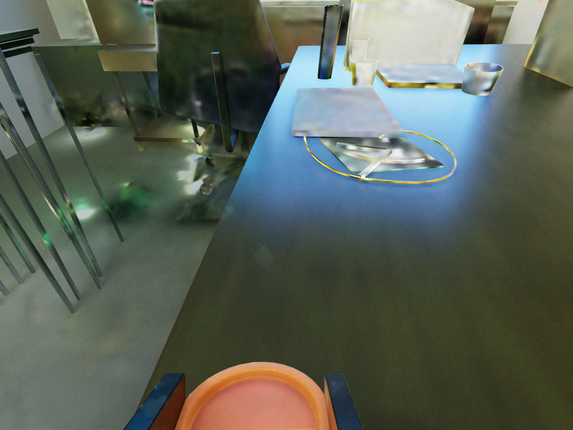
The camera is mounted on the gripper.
From this vantage point, how far off is the white cup at (364, 70)? Roughly 0.888 m from the viewpoint.
For this image, determine the depth of the small round container at (489, 74). The depth is 0.793 m.
quick check: the flat grey slab at (347, 120) or the tall dark container at (328, 53) closer to cam? Should be the flat grey slab.
Figure out the depth difference between point (195, 176) and the closer point (96, 380) 1.006 m, approximately.
How far off is point (26, 366) from whoever took this picture? 1.040 m, roughly.
Is point (248, 204) nearer the camera than point (120, 199), or is it the reverse? Going with point (248, 204).
How far is point (427, 341) from me, looking through this camera? The camera is 0.283 m from point (427, 341).
